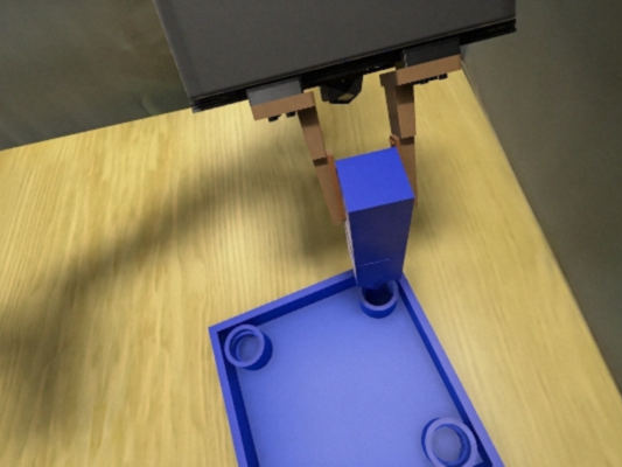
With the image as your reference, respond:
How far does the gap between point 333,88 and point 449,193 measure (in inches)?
7.67

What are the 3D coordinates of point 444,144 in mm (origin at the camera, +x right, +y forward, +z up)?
(135, 372, 91)

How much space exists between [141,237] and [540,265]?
14.73 inches

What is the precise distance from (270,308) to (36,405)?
0.732 feet

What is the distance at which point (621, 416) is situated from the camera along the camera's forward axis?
0.815 ft

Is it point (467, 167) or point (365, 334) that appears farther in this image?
point (467, 167)

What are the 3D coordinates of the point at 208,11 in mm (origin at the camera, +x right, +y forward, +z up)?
(-39, 139, 84)

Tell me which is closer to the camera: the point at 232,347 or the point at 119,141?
the point at 232,347

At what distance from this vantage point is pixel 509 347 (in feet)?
0.915

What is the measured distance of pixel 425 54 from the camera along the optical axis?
5.89 inches

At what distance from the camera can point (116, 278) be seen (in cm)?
36.5

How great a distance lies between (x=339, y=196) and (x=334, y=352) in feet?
0.521

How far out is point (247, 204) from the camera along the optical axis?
1.241 feet

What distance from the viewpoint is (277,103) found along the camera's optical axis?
0.155 metres

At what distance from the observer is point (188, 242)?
370 mm

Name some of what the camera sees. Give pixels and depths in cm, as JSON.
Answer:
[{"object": "blue table leg", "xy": [389, 207], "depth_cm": 16.1}]

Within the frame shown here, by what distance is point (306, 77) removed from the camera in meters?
0.157
